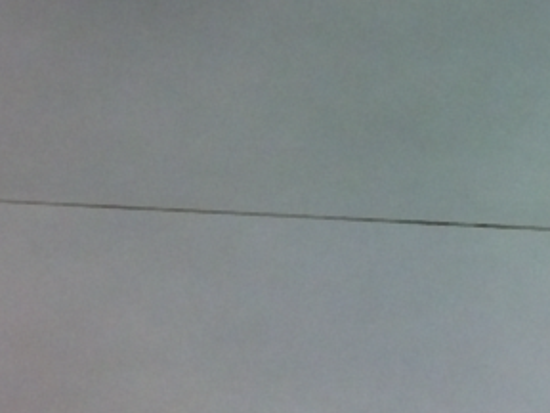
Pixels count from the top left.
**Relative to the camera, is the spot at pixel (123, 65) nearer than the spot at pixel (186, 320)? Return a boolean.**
False

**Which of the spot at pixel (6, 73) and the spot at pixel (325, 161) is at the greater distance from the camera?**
The spot at pixel (6, 73)

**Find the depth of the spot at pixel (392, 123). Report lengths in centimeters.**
~56.9 centimeters

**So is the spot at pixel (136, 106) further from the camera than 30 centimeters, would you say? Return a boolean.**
True

